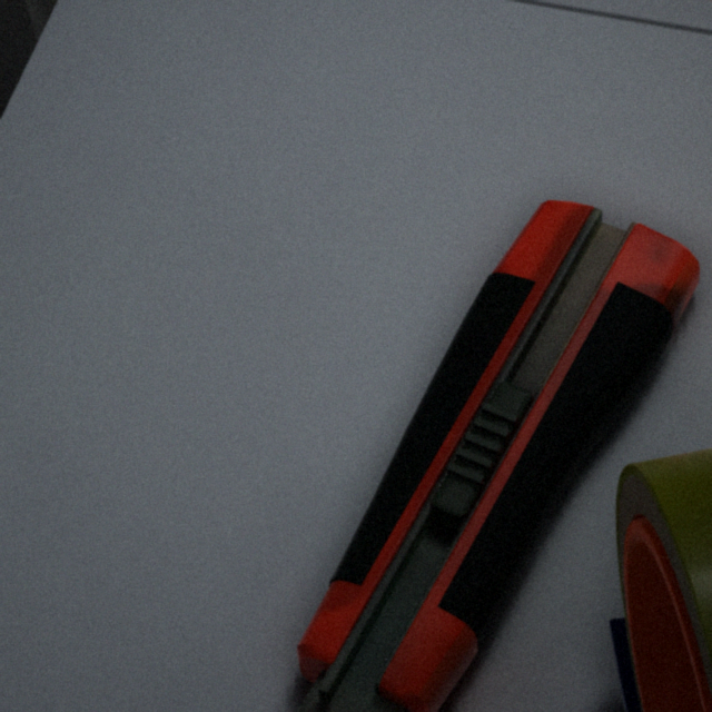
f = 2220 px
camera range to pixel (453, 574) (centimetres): 43.9
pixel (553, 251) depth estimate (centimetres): 48.1
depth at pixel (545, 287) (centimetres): 47.5
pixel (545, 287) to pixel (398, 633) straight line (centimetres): 8.5
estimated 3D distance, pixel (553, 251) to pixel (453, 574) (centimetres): 8.1
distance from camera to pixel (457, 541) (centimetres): 44.4
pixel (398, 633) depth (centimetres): 43.9
